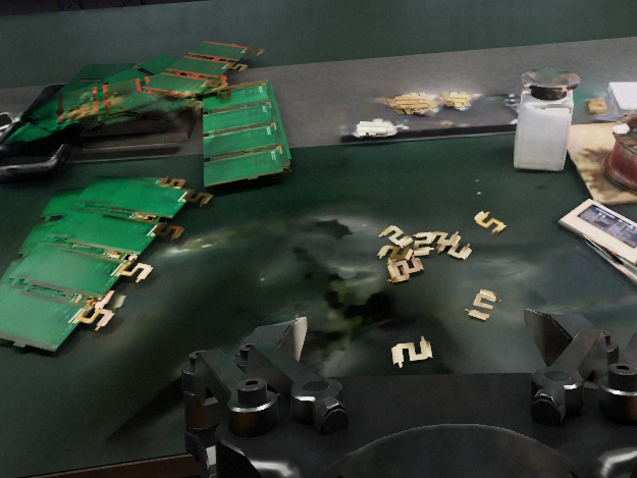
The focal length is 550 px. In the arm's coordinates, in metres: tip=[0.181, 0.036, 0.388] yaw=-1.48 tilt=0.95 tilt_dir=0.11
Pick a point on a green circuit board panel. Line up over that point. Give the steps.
Green circuit board panel: pixel (260, 138)
Where the gripper would land: below the picture
Offset right in the picture ≈ -0.156 m
Offset up in the picture ≈ 0.374 m
Picture right, in the arm's axes = (cos(yaw), sin(yaw)) = (cos(-1.48), sin(-1.48)) = (0.091, -0.996)
Picture up, in the arm's axes = (-sin(yaw), cos(yaw)) = (0.996, 0.091)
Move = offset right × picture right + offset up × picture up = -0.156 × (0.091, -0.996) + 0.374 × (0.996, 0.091) = (0.358, 0.189) m
New position = tip + move = (0.181, 0.036) + (0.358, 0.189) = (0.539, 0.225) m
Distance to move = √(0.358² + 0.189²) = 0.405 m
Lined up before moving (within 0.02 m)? 0.405 ≥ 0.02, so no
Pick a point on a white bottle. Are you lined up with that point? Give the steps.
White bottle: pixel (549, 142)
Where the gripper would land: below the picture
Offset right in the picture ≈ 0.150 m
Offset up in the picture ≈ 0.309 m
Picture right, in the arm's axes = (cos(yaw), sin(yaw)) = (cos(-1.48), sin(-1.48)) = (0.091, -0.996)
Picture up, in the arm's axes = (-sin(yaw), cos(yaw)) = (0.996, 0.091)
Move = offset right × picture right + offset up × picture up = 0.150 × (0.091, -0.996) + 0.309 × (0.996, 0.091) = (0.321, -0.121) m
New position = tip + move = (0.181, 0.036) + (0.321, -0.121) = (0.502, -0.085) m
Distance to move = √(0.321² + (-0.121)²) = 0.343 m
Lined up (within 0.02 m)? 0.343 ≥ 0.02, so no
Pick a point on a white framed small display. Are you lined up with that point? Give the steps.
White framed small display: pixel (595, 218)
Where the gripper would land: below the picture
Offset right in the picture ≈ 0.175 m
Offset up in the picture ≈ 0.225 m
Picture right, in the arm's axes = (cos(yaw), sin(yaw)) = (cos(-1.48), sin(-1.48)) = (0.091, -0.996)
Picture up, in the arm's axes = (-sin(yaw), cos(yaw)) = (0.996, 0.091)
Move = offset right × picture right + offset up × picture up = 0.175 × (0.091, -0.996) + 0.225 × (0.996, 0.091) = (0.240, -0.154) m
New position = tip + move = (0.181, 0.036) + (0.240, -0.154) = (0.421, -0.118) m
Distance to move = √(0.240² + (-0.154)²) = 0.285 m
Lined up (within 0.02 m)? 0.285 ≥ 0.02, so no
